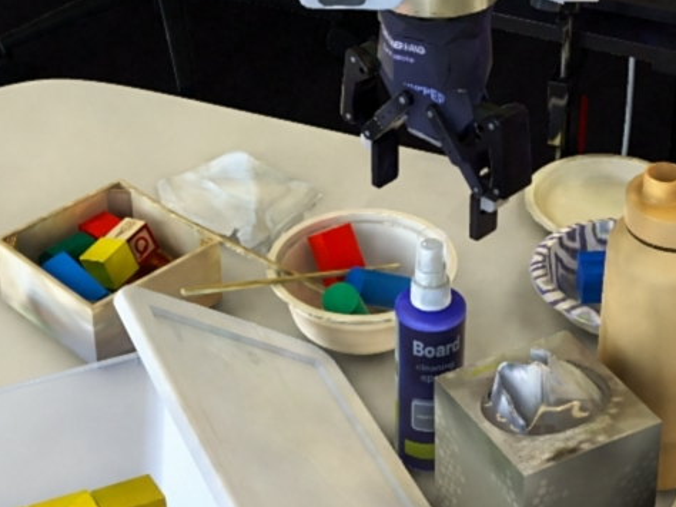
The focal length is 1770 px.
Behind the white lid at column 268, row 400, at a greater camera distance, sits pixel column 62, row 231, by 0.22 metres.
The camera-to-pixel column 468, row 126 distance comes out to 1.14 metres.
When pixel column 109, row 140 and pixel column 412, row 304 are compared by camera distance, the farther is pixel column 109, row 140.
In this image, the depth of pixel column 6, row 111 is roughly 1.73 metres.
